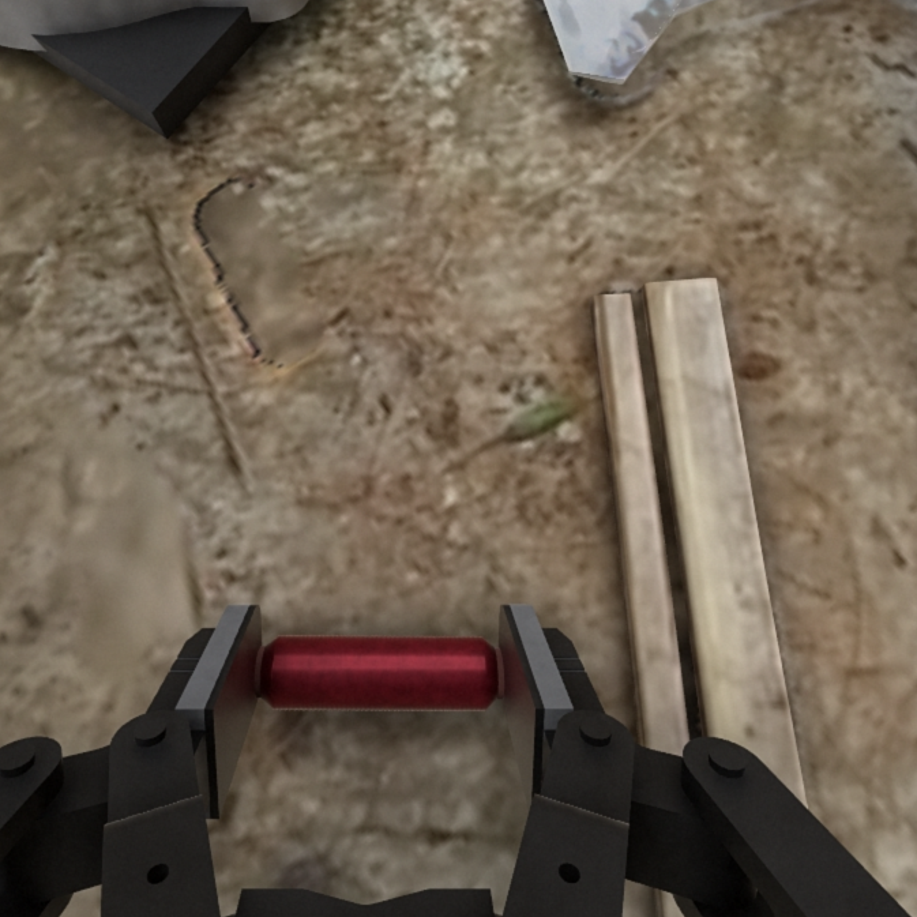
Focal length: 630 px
Prompt: how should u move the fingers to reach the wooden slat at 646,521 (side, height, depth)
A rough figure will do. Spell it out.
Response: right by seven centimetres; up by two centimetres; forward by two centimetres

